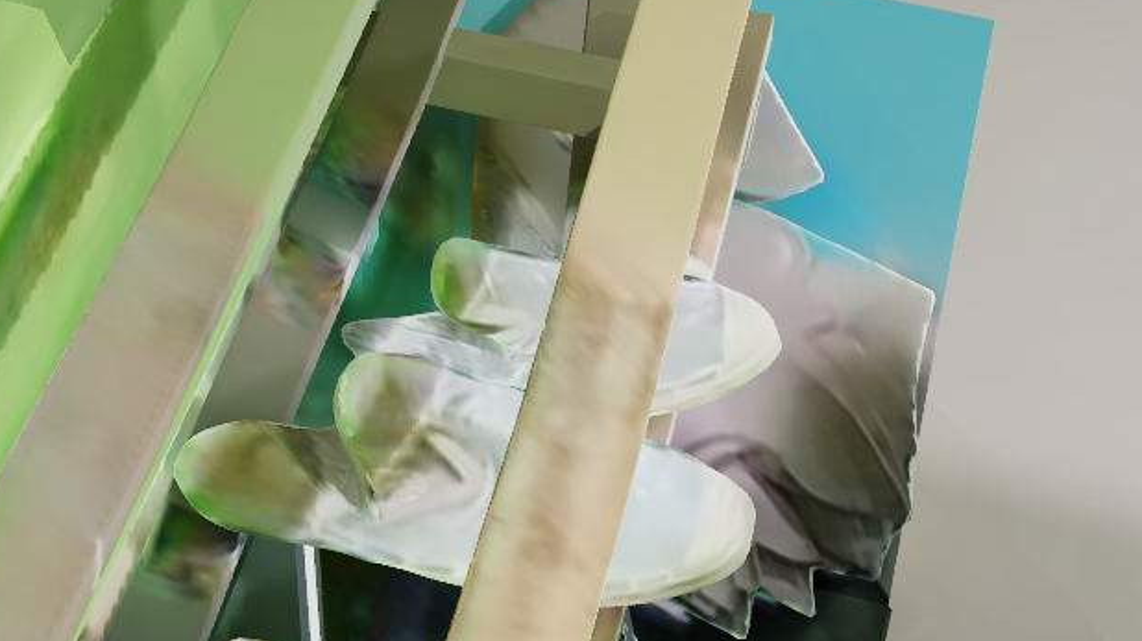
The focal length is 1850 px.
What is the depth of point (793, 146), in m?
1.227
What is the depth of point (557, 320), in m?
0.638
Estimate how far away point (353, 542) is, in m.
0.809
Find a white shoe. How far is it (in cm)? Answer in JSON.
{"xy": [396, 495], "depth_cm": 78.6}
